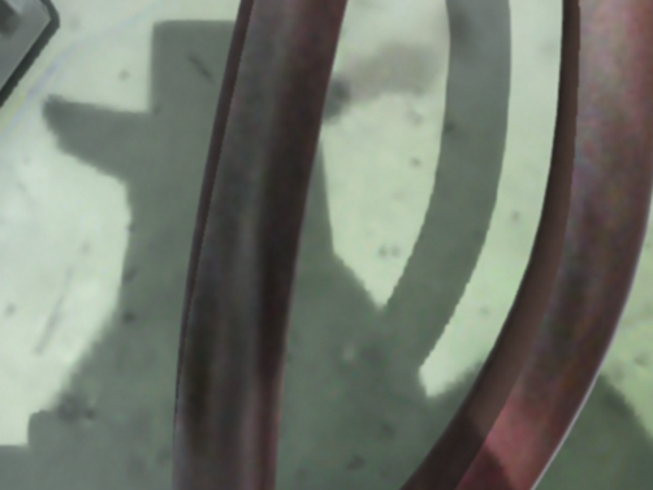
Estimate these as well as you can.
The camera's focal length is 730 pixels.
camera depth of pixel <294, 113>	82 mm.
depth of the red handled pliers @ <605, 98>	91 mm.
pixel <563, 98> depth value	96 mm.
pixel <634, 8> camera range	91 mm.
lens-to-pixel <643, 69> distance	91 mm.
